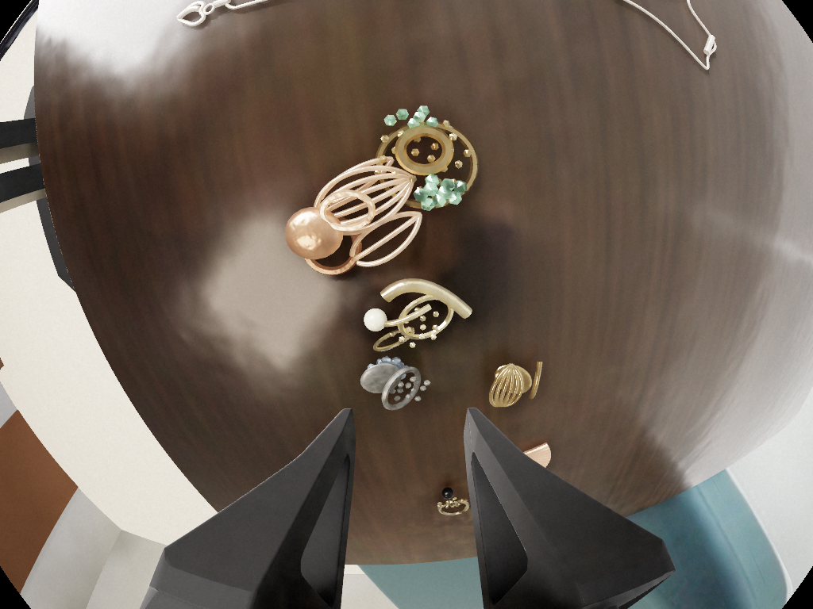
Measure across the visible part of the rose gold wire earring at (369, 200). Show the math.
Real size ≈ 2.8 cm
Edge pixels: (346, 170), (405, 248)
Apparent size = √((405 - 346)² + (248 - 170)²) = 98 px
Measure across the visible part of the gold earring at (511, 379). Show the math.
Real size ≈ 1.8 cm
Edge pixels: (489, 402), (523, 368)
Apparent size = √((523 - 489)² + (402 - 368)²) = 48 px
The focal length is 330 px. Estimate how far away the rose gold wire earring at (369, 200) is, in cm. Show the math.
Distance = focal length × real size / apparent size = 330 × 2.8 / 98 = 9.4 cm
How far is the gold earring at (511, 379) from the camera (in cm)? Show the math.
Distance = focal length × real size / apparent size = 330 × 1.8 / 48 = 12.4 cm
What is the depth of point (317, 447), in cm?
7.5
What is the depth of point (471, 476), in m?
0.093
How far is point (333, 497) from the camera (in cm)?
8.6
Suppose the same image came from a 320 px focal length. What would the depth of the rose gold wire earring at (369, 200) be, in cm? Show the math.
Distance = focal length × real size / apparent size = 320 × 2.8 / 98 = 9.1 cm
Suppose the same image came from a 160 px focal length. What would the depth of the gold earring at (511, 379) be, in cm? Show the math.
Distance = focal length × real size / apparent size = 160 × 1.8 / 48 = 6.0 cm
